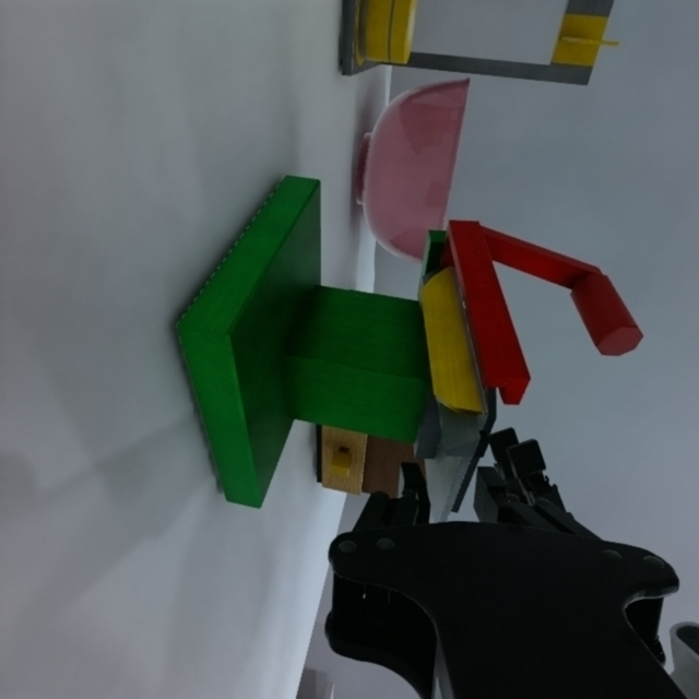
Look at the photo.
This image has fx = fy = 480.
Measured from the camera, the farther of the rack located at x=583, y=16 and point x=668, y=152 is point x=668, y=152.
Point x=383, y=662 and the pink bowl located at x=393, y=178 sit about three hundred three millimetres from each other.
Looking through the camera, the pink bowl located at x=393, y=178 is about three hundred forty-five millimetres away.
